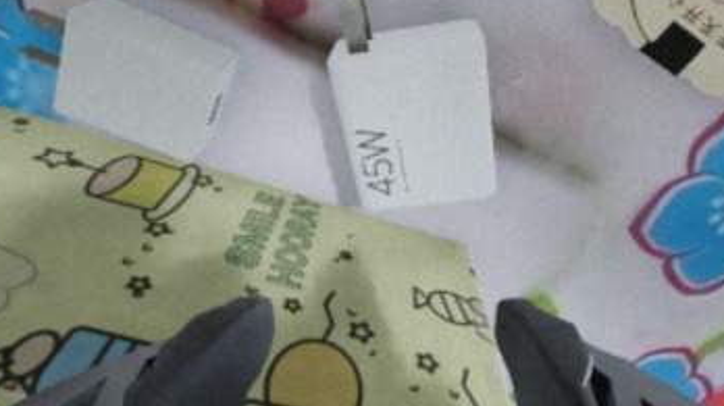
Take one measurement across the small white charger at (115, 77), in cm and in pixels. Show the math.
True size ≈ 4.2 cm
Endpoints: (96, 128), (141, 10)
Size in the image = √((141 - 96)² + (128 - 10)²) = 126 px
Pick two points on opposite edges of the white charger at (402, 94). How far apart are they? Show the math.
True size ≈ 4.6 cm
Endpoints: (337, 100), (488, 88)
Size in the image = √((488 - 337)² + (100 - 88)²) = 151 px
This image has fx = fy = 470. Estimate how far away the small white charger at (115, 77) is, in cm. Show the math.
Distance from the camera = focal length × true size / size in the image = 470 × 4.2 / 126 = 15.7 cm
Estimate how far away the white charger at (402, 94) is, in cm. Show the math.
Distance from the camera = focal length × true size / size in the image = 470 × 4.6 / 151 = 14.3 cm
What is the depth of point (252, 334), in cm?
7.4
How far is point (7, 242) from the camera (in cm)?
12.8
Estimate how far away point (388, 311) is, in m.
0.154
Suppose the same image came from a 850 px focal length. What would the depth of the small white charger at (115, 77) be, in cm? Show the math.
Distance from the camera = focal length × true size / size in the image = 850 × 4.2 / 126 = 28.3 cm
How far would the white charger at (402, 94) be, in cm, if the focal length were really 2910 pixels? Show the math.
Distance from the camera = focal length × true size / size in the image = 2910 × 4.6 / 151 = 88.6 cm
